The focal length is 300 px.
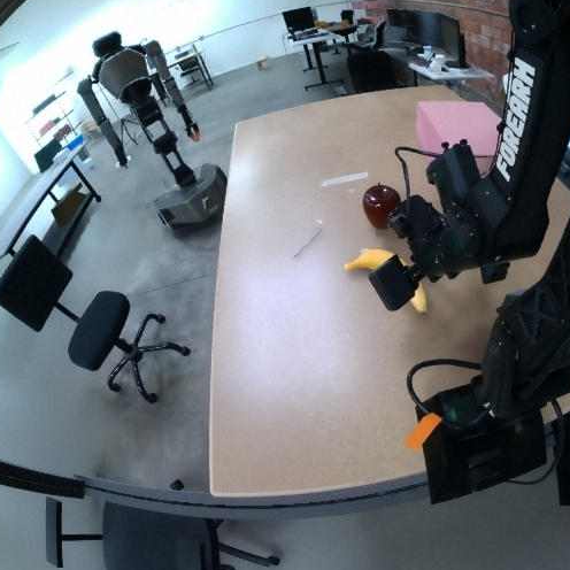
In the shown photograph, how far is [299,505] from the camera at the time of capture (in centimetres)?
33.2

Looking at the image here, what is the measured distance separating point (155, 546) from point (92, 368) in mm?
832

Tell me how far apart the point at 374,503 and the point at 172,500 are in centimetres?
30.3

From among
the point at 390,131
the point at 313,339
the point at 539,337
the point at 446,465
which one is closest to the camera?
the point at 539,337

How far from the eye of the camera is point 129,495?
1.240 feet

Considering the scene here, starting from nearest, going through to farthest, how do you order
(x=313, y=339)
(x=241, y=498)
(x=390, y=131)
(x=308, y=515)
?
1. (x=308, y=515)
2. (x=241, y=498)
3. (x=313, y=339)
4. (x=390, y=131)

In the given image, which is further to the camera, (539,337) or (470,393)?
(470,393)

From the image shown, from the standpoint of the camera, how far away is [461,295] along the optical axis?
0.436 meters

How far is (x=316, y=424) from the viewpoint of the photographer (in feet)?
1.269

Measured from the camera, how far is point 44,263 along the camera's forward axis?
1.176 m

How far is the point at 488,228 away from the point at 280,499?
0.405 m

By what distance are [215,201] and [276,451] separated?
79.95 inches

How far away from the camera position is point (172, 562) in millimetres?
611

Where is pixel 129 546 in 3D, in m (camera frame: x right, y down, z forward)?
(-0.547, 0.922, 0.652)

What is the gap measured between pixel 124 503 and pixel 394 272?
0.573 meters

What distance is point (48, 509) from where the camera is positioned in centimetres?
57.1

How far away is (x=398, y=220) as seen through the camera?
336 millimetres

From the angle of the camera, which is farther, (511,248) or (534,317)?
(511,248)

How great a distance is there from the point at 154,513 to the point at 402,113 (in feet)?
5.236

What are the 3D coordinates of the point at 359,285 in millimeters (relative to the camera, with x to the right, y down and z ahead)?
(128, 1, 502)

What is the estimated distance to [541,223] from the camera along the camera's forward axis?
17.4cm

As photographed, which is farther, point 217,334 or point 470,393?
point 217,334

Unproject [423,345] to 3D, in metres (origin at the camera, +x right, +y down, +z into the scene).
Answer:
(0.209, 0.092, 0.410)
